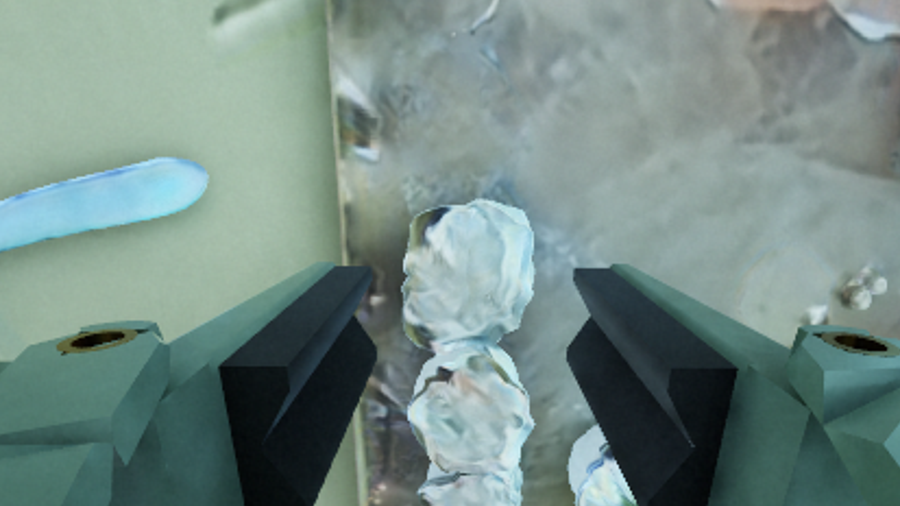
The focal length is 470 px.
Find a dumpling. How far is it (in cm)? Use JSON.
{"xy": [465, 282], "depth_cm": 11.6}
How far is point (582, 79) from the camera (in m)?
0.12
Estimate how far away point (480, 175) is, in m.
0.13
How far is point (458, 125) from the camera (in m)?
0.12
